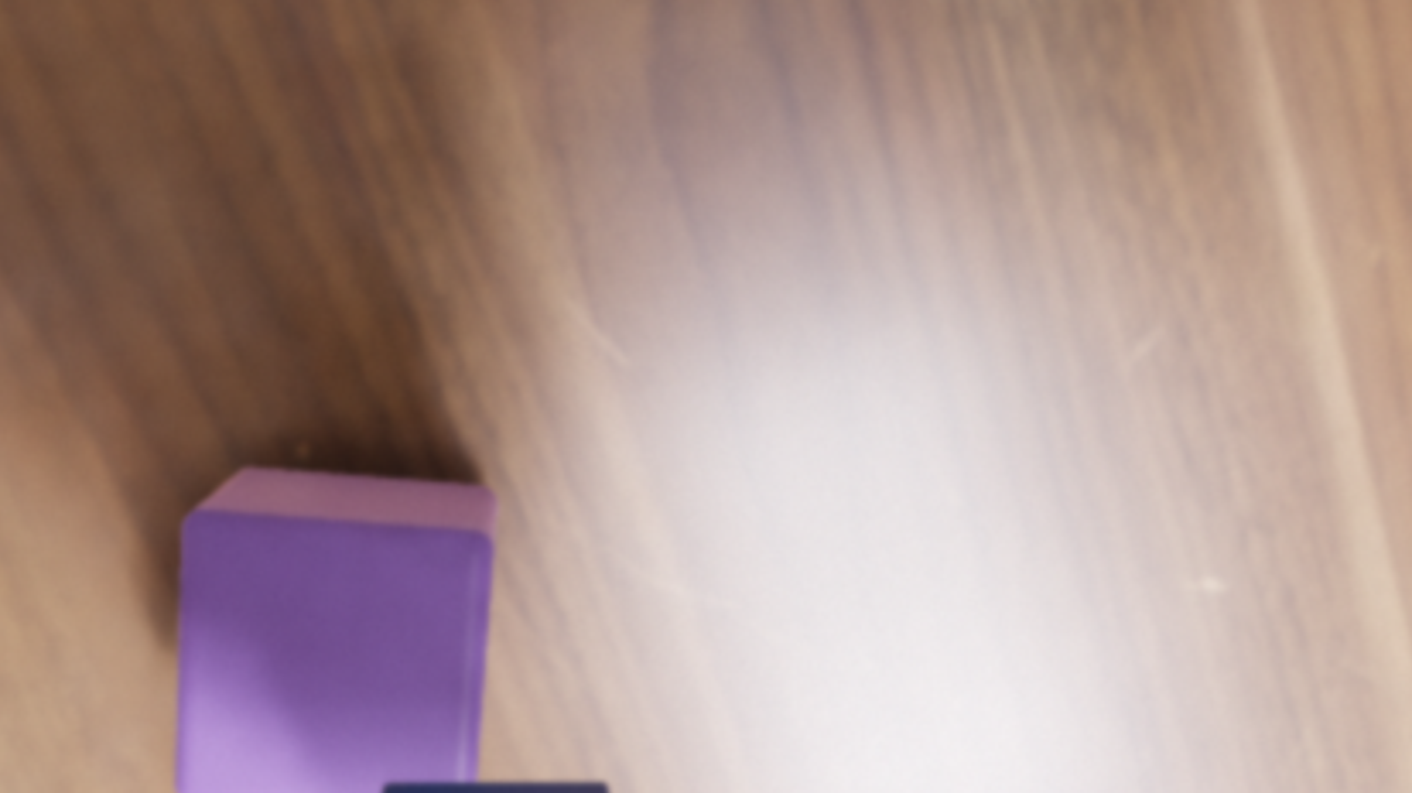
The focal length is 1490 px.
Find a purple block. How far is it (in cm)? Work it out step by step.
Location: (336, 596)
Endpoints: (178, 632), (484, 656)
Span in pixels = √((484 - 178)² + (656 - 632)²) = 307 px
Actual span ≈ 4.1 cm
Depth = focal length · actual span / span in pixels = 1490 · 4.1 / 307 = 19.9 cm
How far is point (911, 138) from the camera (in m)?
0.223
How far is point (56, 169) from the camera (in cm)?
22.4
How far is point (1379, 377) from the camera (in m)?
0.231
